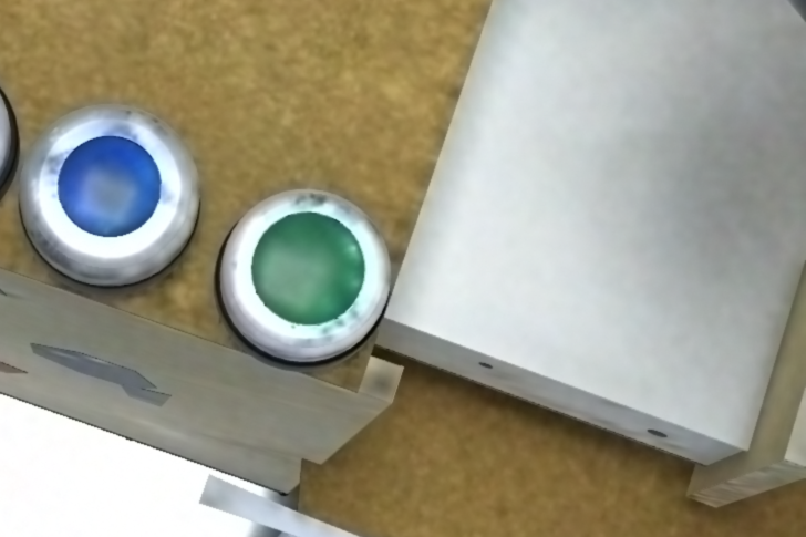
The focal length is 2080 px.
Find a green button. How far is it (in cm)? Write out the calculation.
Location: (324, 276)
Opposite edges: (251, 269), (364, 269)
Size in pixels = 364 − 251 = 113 px
Real size ≈ 4.3 cm
Distance from the camera = focal length × real size / size in pixels = 2080 × 4.3 / 113 = 79.2 cm
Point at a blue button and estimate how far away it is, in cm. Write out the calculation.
Location: (105, 274)
Opposite edges: (109, 104), (109, 295)
Size in pixels = 295 − 104 = 191 px
Real size ≈ 7.5 cm
Distance from the camera = focal length × real size / size in pixels = 2080 × 7.5 / 191 = 81.7 cm
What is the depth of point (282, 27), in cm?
86.0
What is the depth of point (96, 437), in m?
1.244
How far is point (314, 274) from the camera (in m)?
0.798
